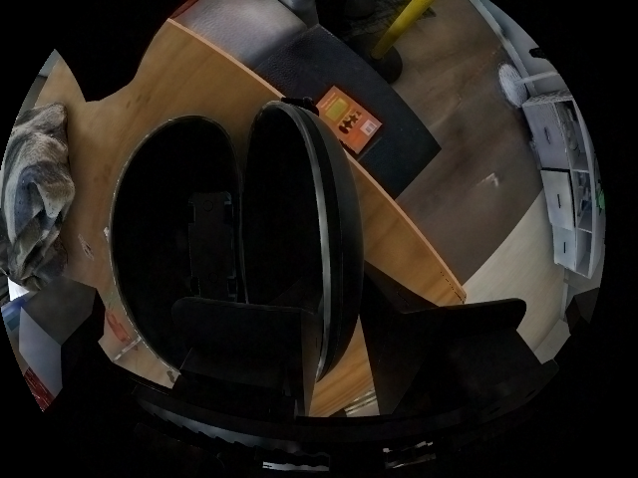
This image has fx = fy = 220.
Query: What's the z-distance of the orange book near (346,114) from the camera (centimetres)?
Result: approx. 59.5 centimetres
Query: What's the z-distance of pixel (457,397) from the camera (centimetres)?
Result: approx. 3.0 centimetres
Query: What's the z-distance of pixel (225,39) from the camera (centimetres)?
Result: approx. 47.6 centimetres
